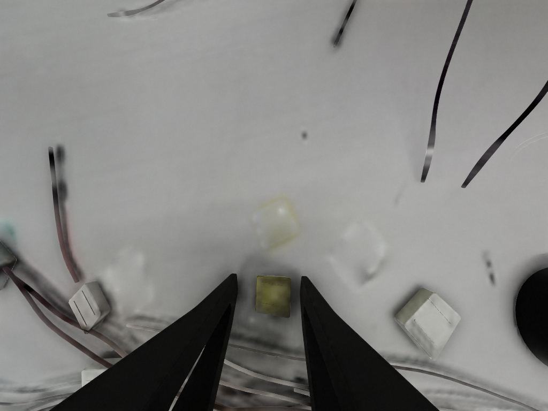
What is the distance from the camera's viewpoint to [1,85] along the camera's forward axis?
0.126m

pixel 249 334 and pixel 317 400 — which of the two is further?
pixel 249 334

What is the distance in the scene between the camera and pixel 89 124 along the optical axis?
120 millimetres

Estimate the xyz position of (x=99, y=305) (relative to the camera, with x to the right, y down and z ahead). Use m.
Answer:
(-0.100, 0.057, 0.100)

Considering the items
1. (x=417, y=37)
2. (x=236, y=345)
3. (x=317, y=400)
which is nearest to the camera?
(x=317, y=400)

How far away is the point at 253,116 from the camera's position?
11.7 cm

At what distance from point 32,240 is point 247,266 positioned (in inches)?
5.46

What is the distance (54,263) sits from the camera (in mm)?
109

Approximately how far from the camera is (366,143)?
0.113 metres

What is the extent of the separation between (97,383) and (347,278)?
4.13 inches

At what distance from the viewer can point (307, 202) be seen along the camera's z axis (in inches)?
4.31

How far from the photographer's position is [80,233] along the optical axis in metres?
0.111

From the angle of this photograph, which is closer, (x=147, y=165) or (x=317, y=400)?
(x=317, y=400)

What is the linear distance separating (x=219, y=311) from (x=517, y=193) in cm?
18.2

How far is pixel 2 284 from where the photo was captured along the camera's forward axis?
10.7cm

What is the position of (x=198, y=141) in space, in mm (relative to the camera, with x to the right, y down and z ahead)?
(-51, -43, 116)

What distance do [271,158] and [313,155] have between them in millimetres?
27

